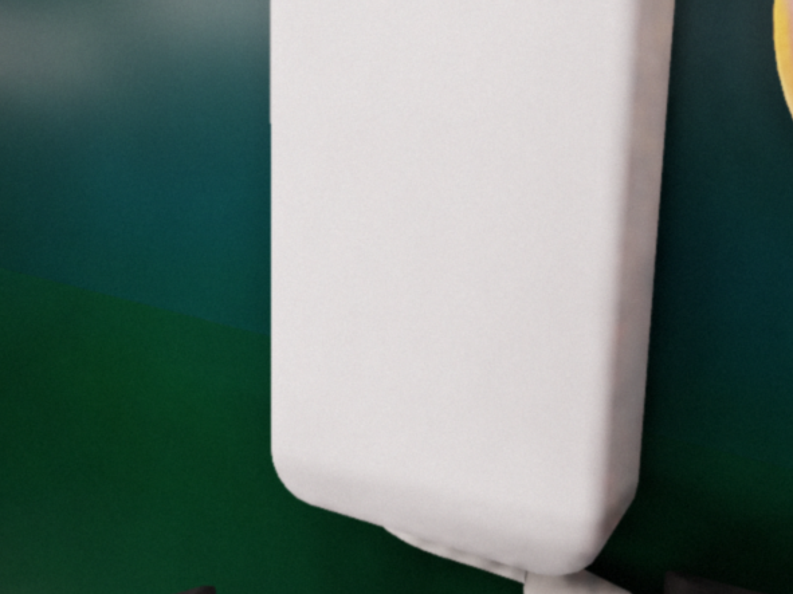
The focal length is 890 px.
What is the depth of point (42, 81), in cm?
23.5
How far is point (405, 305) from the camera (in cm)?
15.9
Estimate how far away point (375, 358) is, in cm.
16.3
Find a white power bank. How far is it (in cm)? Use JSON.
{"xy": [460, 129], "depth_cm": 14.9}
